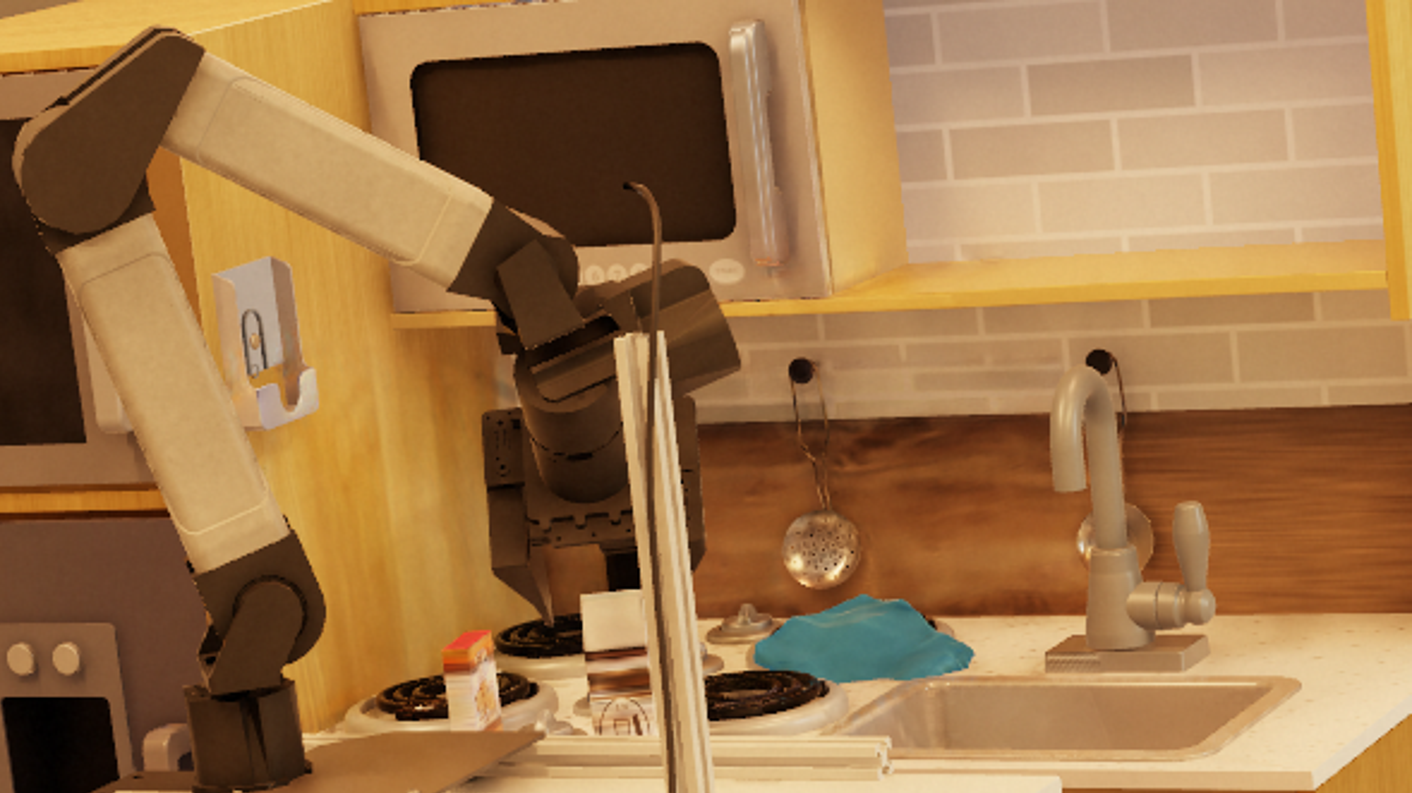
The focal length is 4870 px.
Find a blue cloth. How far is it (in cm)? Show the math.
Pixel: (830, 655)
Endpoints: (755, 645), (946, 633)
Span in the image = sqrt((946 - 755)^2 + (645 - 633)^2) = 191 px
Physical span ≈ 12.1 cm
Depth = focal length * physical span / span in the image = 4870 * 12.1 / 191 = 308.5 cm
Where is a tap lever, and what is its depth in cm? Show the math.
Pixel: (1192, 511)
Endpoints: (1186, 503), (1198, 591)
Span in the image = sqrt((1198 - 1186)^2 + (591 - 503)^2) = 89 px
Physical span ≈ 5.6 cm
Depth = focal length * physical span / span in the image = 4870 * 5.6 / 89 = 306.4 cm
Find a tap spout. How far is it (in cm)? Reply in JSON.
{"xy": [1089, 391], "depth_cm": 293.3}
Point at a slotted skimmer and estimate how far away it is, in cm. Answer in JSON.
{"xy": [801, 578], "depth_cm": 322.6}
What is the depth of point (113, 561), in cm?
305.2
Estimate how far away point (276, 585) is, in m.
2.67
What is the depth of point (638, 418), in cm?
252.2
